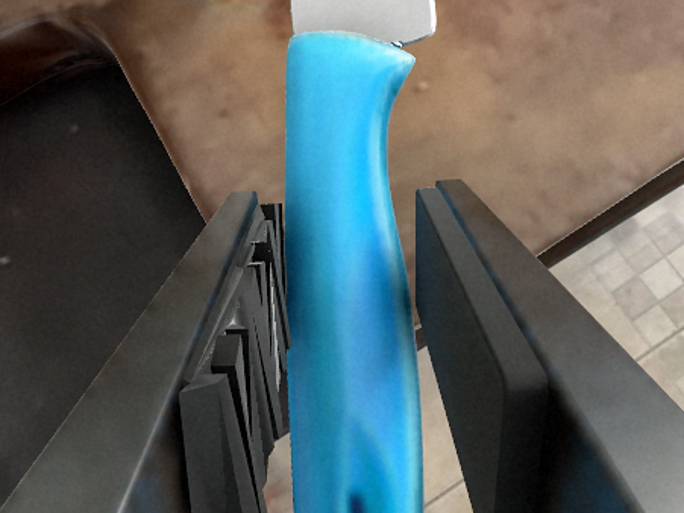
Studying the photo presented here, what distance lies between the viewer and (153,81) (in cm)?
14.8

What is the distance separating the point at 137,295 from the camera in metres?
0.16

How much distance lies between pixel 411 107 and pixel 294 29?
58 mm

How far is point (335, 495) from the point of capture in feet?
0.26

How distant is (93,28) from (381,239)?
0.373 feet

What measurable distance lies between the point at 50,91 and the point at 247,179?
0.263 feet

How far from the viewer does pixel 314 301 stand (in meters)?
0.08

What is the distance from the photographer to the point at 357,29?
0.301 feet

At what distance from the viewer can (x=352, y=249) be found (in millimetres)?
83

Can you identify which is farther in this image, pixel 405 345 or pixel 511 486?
pixel 405 345

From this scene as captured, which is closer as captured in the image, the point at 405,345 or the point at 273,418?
the point at 273,418

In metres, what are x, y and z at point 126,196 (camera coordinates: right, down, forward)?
(-0.063, -0.017, 0.169)

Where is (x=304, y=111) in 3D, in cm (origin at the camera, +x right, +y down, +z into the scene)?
(-0.6, -2.1, 8.5)

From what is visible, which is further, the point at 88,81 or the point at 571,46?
the point at 88,81

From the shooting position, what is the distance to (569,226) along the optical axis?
13.6cm

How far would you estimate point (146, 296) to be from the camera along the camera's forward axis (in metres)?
0.16

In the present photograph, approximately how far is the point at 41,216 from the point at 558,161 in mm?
143

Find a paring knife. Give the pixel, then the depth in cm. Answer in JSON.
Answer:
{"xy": [361, 416], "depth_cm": 8.1}
